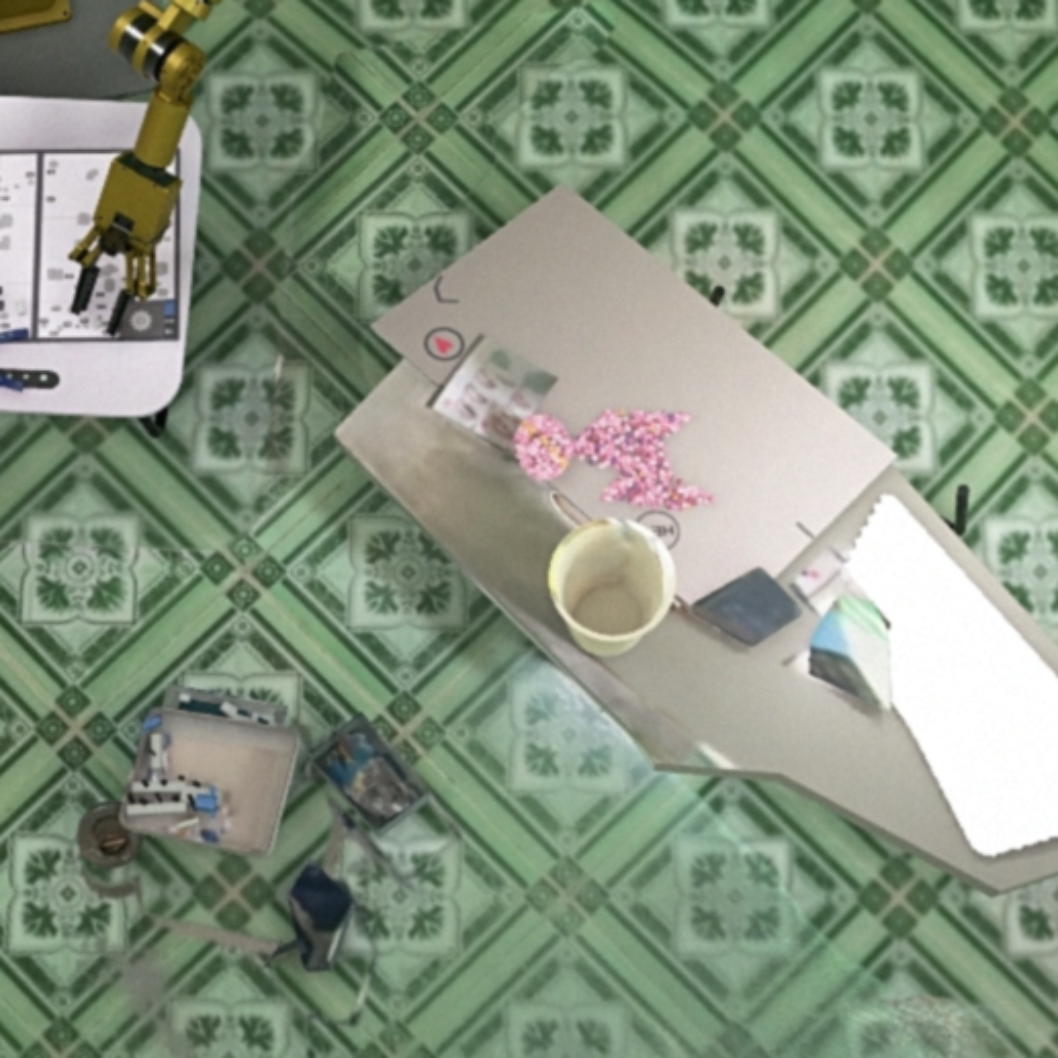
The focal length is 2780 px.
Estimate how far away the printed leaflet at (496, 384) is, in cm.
366.6
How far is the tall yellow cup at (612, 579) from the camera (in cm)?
335.8
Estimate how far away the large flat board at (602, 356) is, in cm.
361.5
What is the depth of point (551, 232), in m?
3.634
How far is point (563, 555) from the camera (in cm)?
333.9
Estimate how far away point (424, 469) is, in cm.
356.2
